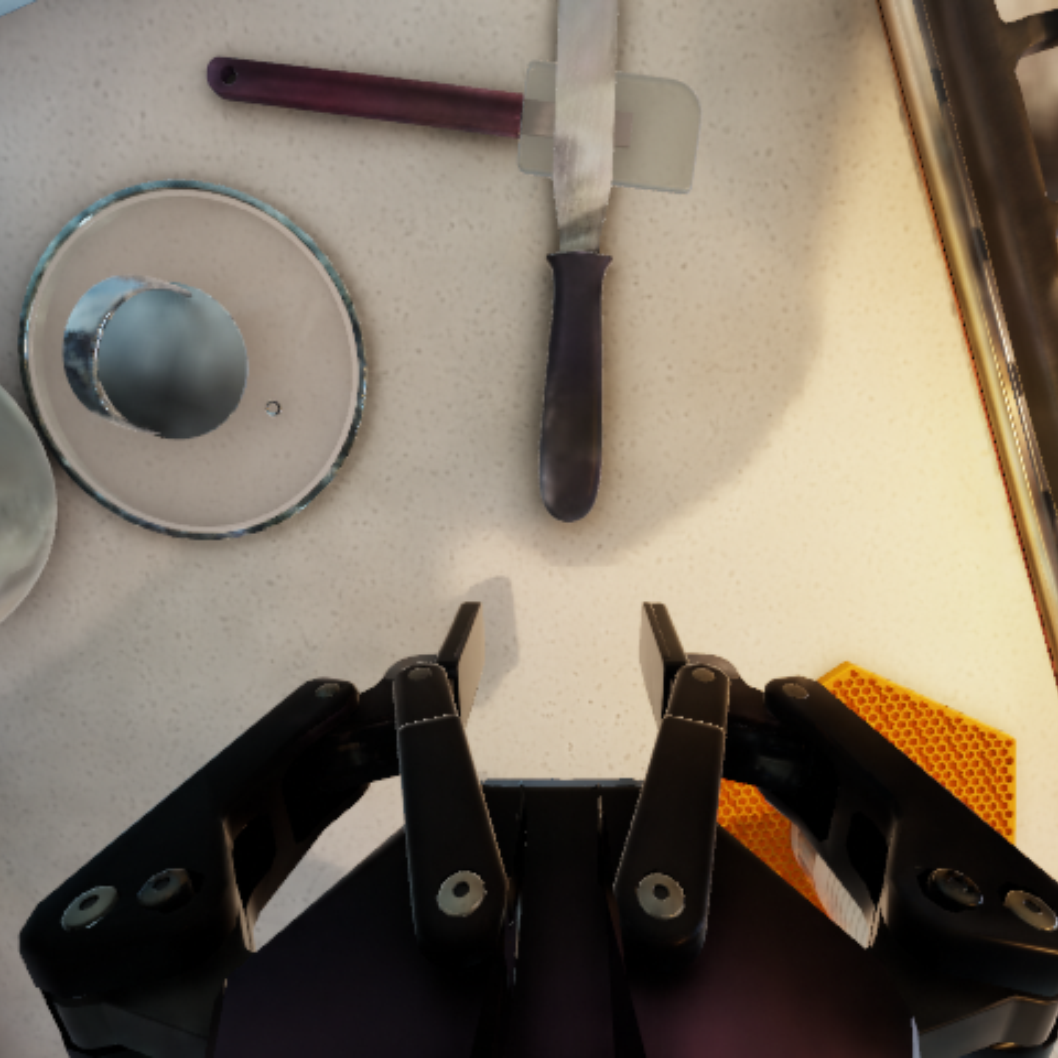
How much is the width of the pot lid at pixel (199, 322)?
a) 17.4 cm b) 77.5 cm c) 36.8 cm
a)
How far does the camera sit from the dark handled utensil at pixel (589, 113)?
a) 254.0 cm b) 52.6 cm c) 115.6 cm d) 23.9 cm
d)
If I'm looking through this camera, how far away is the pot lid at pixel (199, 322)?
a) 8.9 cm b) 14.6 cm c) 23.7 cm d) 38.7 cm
c)
